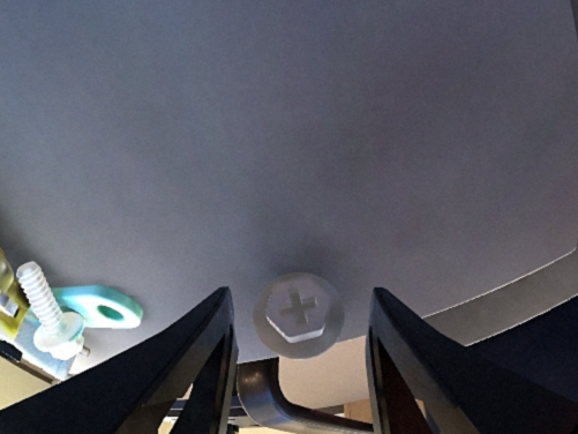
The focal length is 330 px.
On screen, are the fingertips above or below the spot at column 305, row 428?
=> above
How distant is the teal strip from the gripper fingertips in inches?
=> 3.9
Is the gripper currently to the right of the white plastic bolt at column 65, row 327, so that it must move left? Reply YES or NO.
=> YES
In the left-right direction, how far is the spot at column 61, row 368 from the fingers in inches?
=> left by 6.2
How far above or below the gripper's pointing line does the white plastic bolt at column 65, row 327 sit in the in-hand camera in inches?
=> down by 1.9
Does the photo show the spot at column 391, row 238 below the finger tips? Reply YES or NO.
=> NO
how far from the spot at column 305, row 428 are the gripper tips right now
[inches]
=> 10.7
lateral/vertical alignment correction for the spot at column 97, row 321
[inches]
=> left by 4.5, down by 2.2
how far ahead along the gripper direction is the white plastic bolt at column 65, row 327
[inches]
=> 0.7
